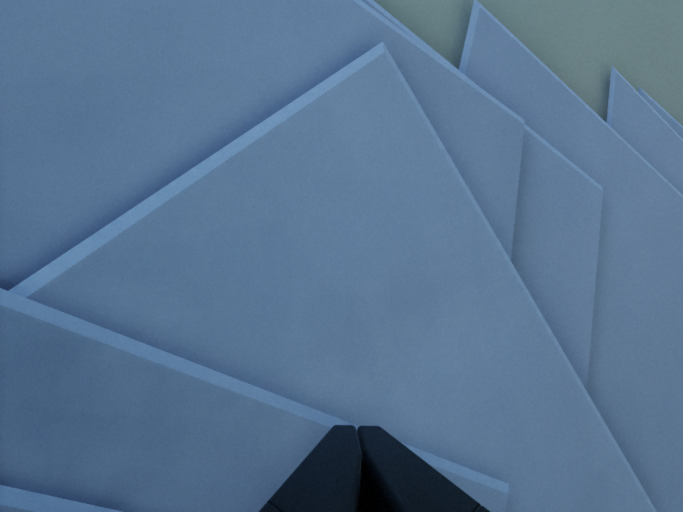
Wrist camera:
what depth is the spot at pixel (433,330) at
6.6 in.
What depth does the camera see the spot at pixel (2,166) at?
4.4 in.
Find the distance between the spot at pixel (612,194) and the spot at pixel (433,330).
5.4 in.
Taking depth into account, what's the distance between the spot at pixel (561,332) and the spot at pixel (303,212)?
4.7 in.
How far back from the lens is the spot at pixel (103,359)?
4.4 in.
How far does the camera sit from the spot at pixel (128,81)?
5.1 in.
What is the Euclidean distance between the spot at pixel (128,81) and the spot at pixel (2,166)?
1.3 in.
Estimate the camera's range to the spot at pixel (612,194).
10.1 in.
